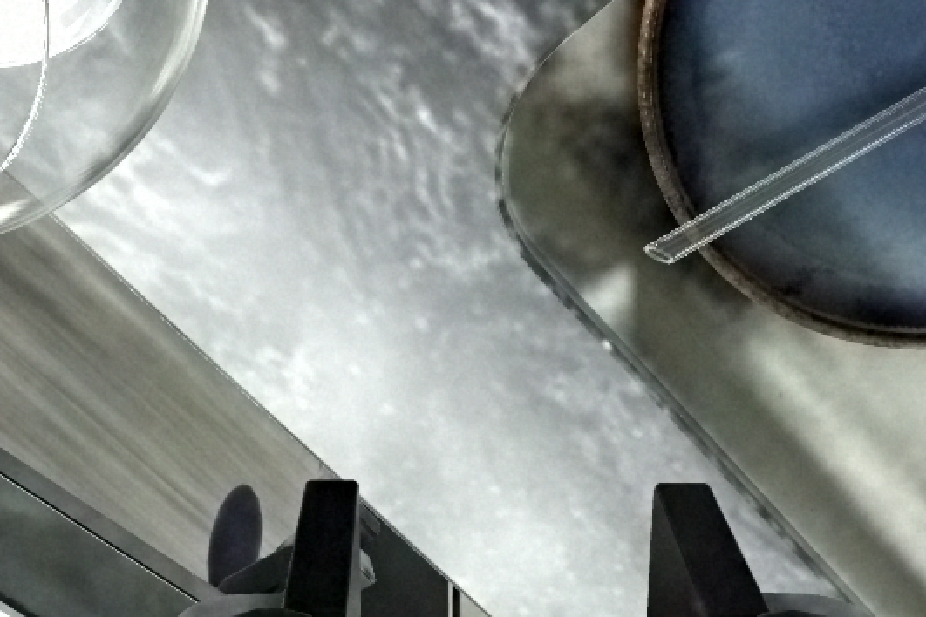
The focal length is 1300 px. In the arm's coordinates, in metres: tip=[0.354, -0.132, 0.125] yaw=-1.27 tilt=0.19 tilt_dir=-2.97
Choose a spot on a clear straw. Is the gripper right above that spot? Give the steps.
Clear straw: pixel (745, 210)
Going straight down, the gripper lands at: (483, 135)
Gap right in the picture ~ 0.092 m
Gap up in the picture ~ -0.063 m
Picture right, in the arm's axes = (cos(yaw), sin(yaw)) = (cos(-1.27), sin(-1.27)) = (0.296, -0.955)
Picture up, in the arm's axes = (-sin(yaw), cos(yaw)) = (0.955, 0.296)
Move = gap right * picture right + gap up * picture up = 0.092 * (0.296, -0.955) + (-0.063) * (0.955, 0.296) = (-0.033, -0.107) m
New position = tip + move = (0.354, -0.132) + (-0.033, -0.107) = (0.321, -0.239) m
Distance to move = sqrt((-0.033)**2 + (-0.107)**2) = 0.112 m
Lined up (within 0.02 m)? 0.112 >= 0.02, so no
